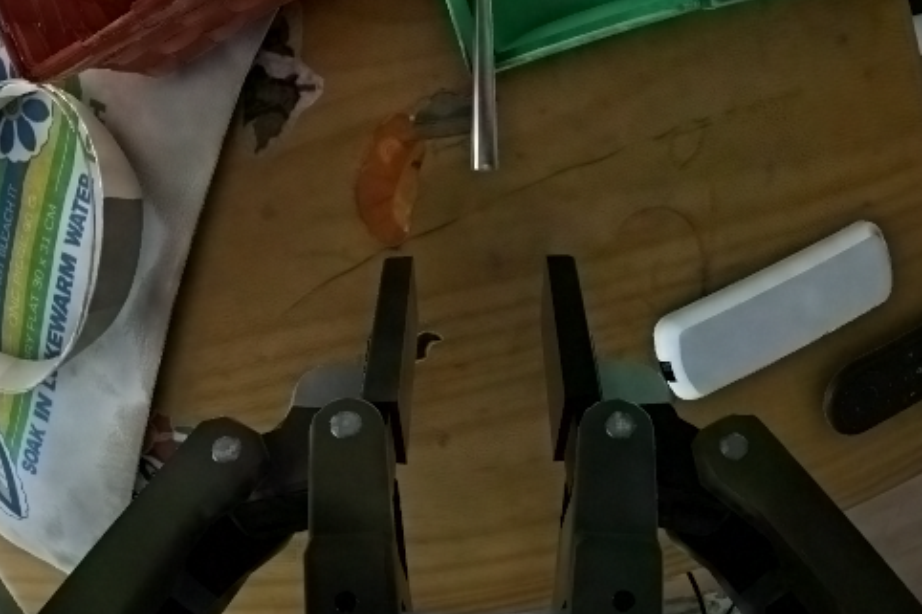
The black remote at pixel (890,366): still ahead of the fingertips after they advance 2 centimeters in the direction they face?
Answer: Yep.
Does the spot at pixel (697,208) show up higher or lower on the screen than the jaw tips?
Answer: Higher.
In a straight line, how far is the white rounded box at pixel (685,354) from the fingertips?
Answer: ~13.4 centimeters.
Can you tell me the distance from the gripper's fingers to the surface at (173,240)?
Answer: ~15.7 centimeters.
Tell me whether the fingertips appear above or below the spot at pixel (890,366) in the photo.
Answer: Above.
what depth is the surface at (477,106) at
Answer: ~18.5 centimeters.
